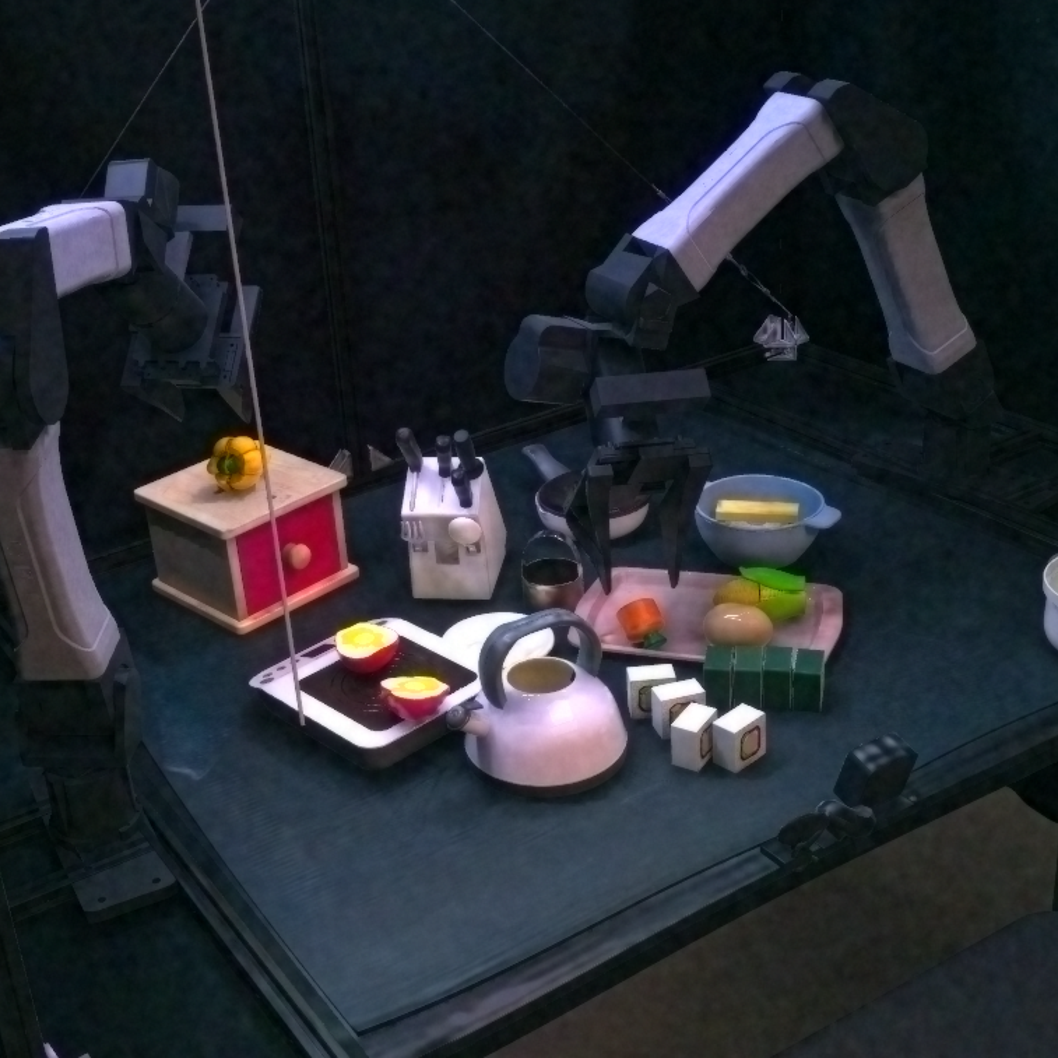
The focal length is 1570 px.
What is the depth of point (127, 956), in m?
1.07
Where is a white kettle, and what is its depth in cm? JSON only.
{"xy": [548, 700], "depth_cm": 117.9}
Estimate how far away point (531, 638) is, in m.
1.39
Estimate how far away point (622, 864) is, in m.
1.10
